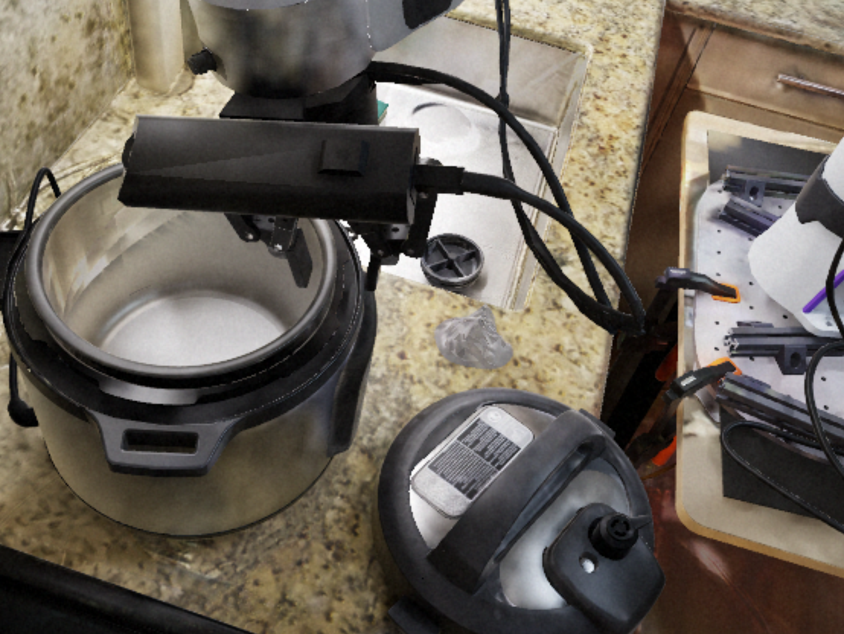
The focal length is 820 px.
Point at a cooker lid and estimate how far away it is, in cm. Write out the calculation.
Location: (517, 525)
Edges: (373, 537), (652, 515)
Span in the image = sqrt((652 - 373)^2 + (537 - 515)^2) = 280 px
True span: about 20.8 cm
Depth = focal length * true span / span in the image = 820 * 20.8 / 280 = 60.9 cm
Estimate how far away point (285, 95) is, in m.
0.38
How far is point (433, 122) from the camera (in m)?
1.23
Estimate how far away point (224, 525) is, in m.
0.58
